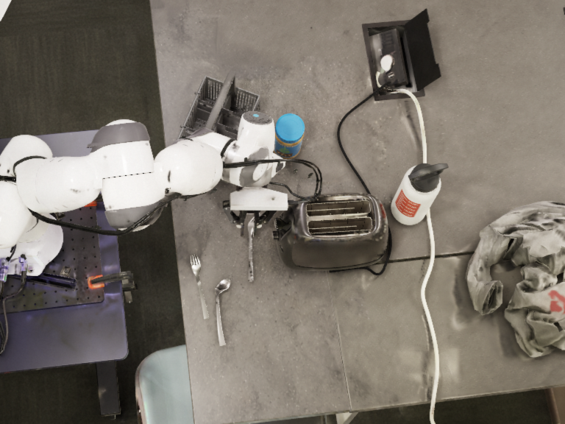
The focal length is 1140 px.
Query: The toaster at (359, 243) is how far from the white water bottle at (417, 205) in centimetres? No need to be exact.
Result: 18 centimeters
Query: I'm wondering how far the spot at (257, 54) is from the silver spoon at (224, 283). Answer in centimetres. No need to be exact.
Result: 64 centimeters
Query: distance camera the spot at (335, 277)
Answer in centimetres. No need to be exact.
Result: 285 centimeters
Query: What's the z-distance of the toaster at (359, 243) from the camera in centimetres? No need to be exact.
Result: 271 centimeters
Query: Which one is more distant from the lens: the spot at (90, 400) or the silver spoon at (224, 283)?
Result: the spot at (90, 400)
